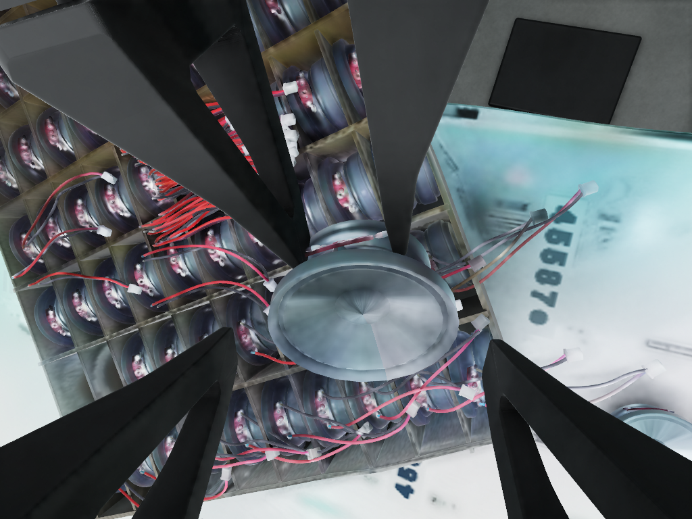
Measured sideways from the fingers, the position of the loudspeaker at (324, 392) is 2.2 centimeters left.
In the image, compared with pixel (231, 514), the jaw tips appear higher.
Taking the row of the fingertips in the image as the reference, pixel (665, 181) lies above it.
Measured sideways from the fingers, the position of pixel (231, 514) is 10.5 centimeters left.
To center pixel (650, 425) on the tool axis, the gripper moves 16.2 centimeters right and 11.5 centimeters down.
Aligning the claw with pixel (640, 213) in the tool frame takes 16.1 centimeters right and 1.8 centimeters down.
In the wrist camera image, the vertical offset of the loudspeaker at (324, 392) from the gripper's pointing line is 11.9 centimeters down.
